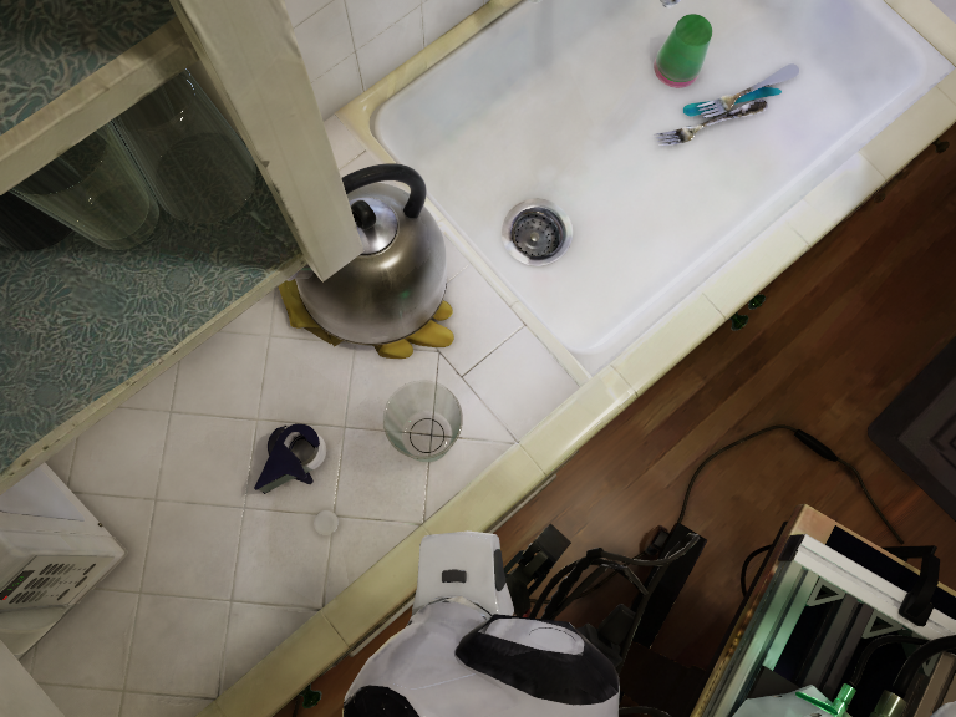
[request] Could you tell me the width of the clear glass at [428, 413], in cm?
[reply] It measures about 8.7cm.
[request] I want the one farther from the camera, the cord at [812, 443] or the steel kettle at [355, 298].
[reply] The cord is further.
[request] Which is more close to camera, the drain basket or the clear glass at [428, 413]?
[reply] The clear glass, by the look of it.
